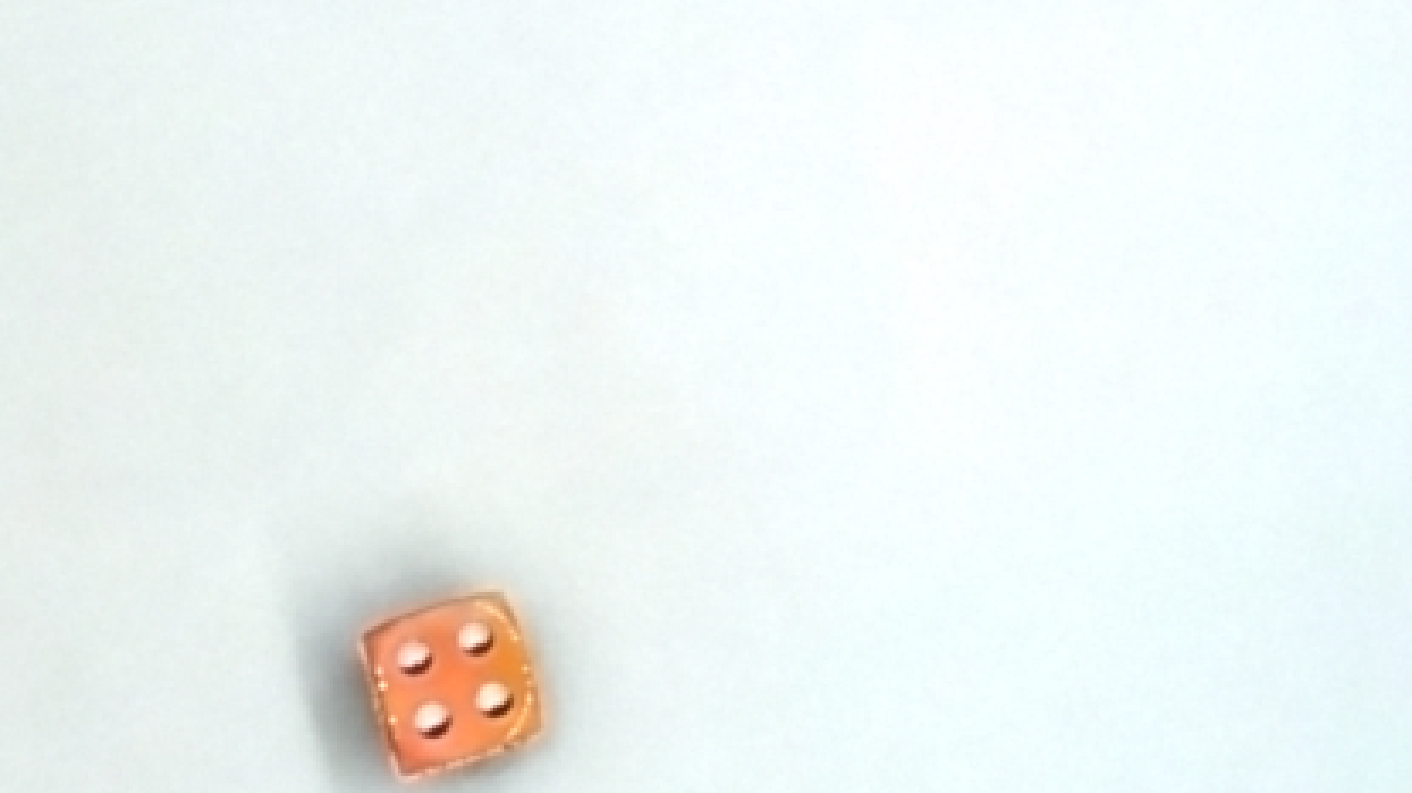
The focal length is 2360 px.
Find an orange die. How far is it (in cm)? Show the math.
Location: (457, 709)
Endpoints: (374, 706), (529, 660)
Apparent span = √((529 − 374)² + (706 − 660)²) = 162 px
True span ≈ 1.2 cm
Depth = focal length × true span / apparent span = 2360 × 1.2 / 162 = 17.5 cm
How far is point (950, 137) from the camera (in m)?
0.210
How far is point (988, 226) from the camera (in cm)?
20.8
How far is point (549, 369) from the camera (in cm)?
19.9
